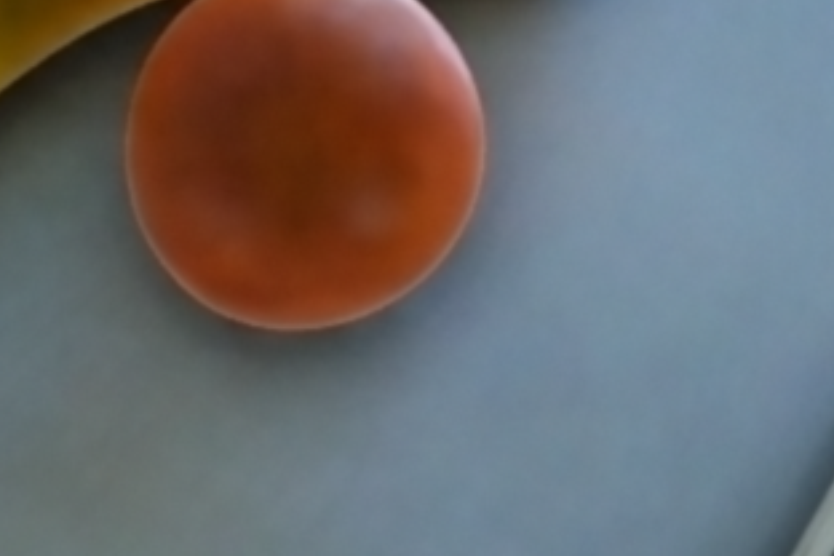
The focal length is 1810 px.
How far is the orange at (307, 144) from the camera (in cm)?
34.5
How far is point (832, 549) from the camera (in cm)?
31.6
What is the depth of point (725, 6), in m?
0.408
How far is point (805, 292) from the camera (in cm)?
38.6
